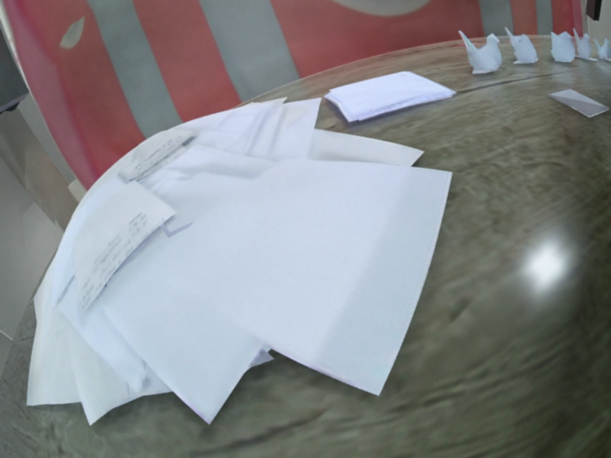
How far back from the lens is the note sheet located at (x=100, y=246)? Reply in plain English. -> Its depth is about 0.120 metres.
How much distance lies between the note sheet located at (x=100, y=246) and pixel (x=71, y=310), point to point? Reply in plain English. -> Best guess: 0.042 metres.
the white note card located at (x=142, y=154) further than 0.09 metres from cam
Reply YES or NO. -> YES
